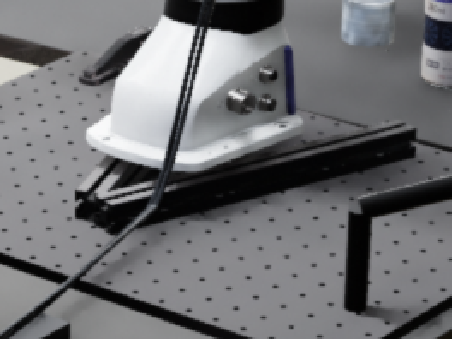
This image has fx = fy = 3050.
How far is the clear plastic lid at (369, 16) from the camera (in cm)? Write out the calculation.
True size ≈ 5.8 cm
Endpoints: (342, 16), (395, 16)
Size in the image = 395 - 342 = 53 px
Distance from the camera = focal length · true size / size in the image = 3050 · 5.8 / 53 = 333.8 cm
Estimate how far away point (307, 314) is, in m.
2.702
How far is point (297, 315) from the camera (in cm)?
269.9
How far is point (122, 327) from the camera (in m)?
2.712
